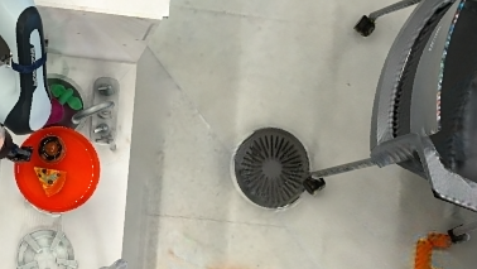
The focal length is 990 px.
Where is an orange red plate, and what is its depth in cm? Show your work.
Position in the image: (81, 158)
Endpoints: (14, 169), (100, 169)
Size in pixels = 100 - 14 = 86 px
Physical size ~ 18.3 cm
Distance = focal length * physical size / size in pixels = 990 * 18.3 / 86 = 210.7 cm
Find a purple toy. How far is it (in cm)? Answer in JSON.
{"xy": [57, 106], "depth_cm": 231.4}
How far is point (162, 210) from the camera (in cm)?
278.6
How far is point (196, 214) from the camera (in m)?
2.799
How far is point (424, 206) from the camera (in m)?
2.892
